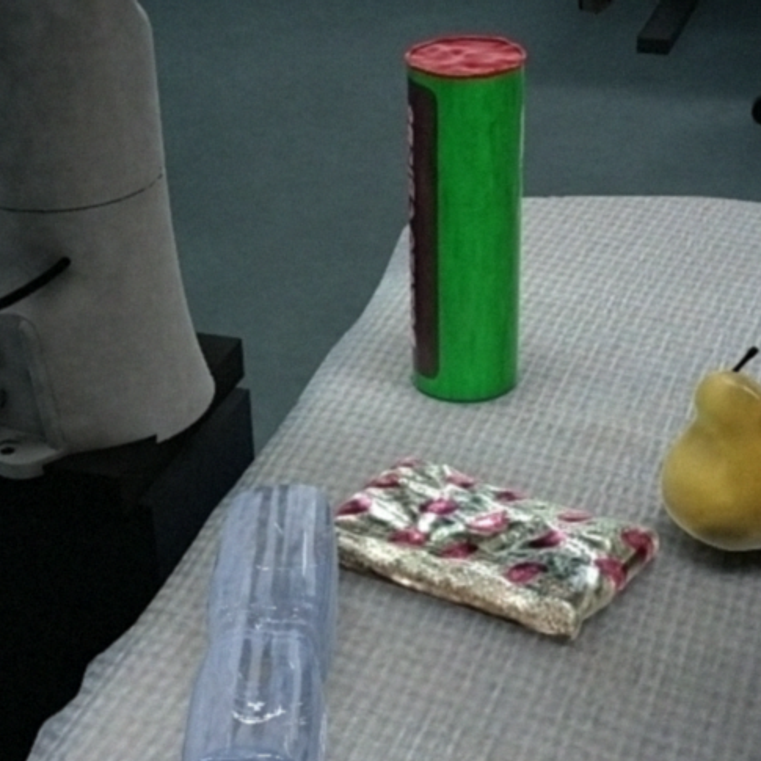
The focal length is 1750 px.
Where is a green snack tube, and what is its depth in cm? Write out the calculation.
Location: (466, 353)
Opposite edges: (465, 36), (465, 403)
Size in pixels = 403 - 36 = 367 px
Physical size ~ 21.1 cm
Depth = focal length * physical size / size in pixels = 1750 * 21.1 / 367 = 100.6 cm
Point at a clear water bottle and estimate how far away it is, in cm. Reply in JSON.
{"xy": [278, 755], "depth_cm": 69.7}
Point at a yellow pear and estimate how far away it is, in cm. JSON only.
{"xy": [738, 444], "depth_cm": 86.5}
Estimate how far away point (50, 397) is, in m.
0.945
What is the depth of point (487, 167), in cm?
96.9
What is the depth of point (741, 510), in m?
0.868
